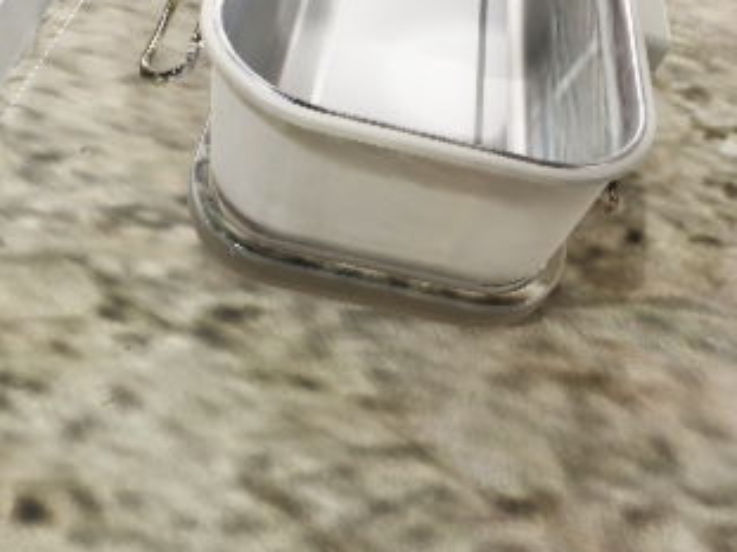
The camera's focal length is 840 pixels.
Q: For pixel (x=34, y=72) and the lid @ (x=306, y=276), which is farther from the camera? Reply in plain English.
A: I'd go with pixel (x=34, y=72).
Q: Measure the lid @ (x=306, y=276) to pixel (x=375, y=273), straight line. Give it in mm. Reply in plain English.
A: Best guess: 20mm.
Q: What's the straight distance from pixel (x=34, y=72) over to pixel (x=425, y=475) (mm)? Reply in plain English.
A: Looks like 180mm.
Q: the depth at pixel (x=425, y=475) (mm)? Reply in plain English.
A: Approximately 225mm.
